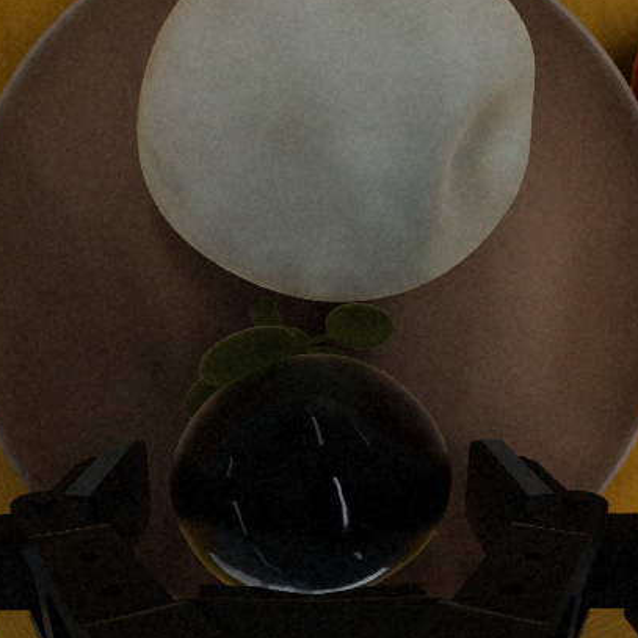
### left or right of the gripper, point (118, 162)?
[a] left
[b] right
[a]

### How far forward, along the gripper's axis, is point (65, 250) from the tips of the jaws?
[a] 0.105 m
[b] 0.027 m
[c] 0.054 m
[b]

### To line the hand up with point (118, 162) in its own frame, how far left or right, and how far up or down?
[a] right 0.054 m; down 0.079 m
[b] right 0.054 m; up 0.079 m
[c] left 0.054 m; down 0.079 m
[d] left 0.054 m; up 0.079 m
[d]

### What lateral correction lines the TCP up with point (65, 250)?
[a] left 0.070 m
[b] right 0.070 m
[a]

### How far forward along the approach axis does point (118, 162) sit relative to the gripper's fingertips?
0.028 m.

